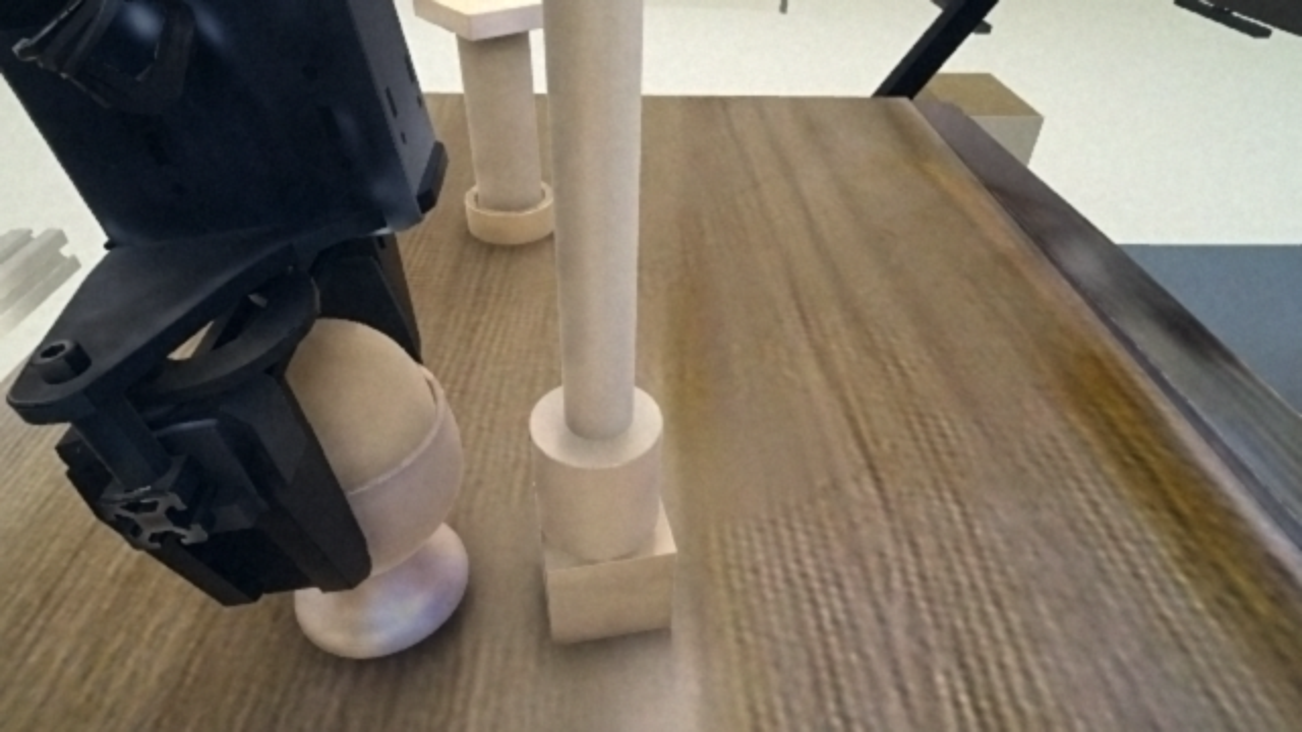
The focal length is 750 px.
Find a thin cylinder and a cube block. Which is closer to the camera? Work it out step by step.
Thin cylinder: at (590, 218), depth ≈ 12.3 cm
Cube block: at (645, 570), depth ≈ 17.2 cm
Comparison: 12.3 < 17.2
Closer: thin cylinder
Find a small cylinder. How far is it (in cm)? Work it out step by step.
Location: (615, 474)
Opposite edges: (533, 471), (661, 471)
Apparent span = 661 − 533 = 128 px
Real span ≈ 2.8 cm
Depth = focal length × real span / apparent span = 750 × 2.8 / 128 = 16.4 cm
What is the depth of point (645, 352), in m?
0.278
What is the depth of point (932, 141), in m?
0.448
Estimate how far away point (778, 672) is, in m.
0.180
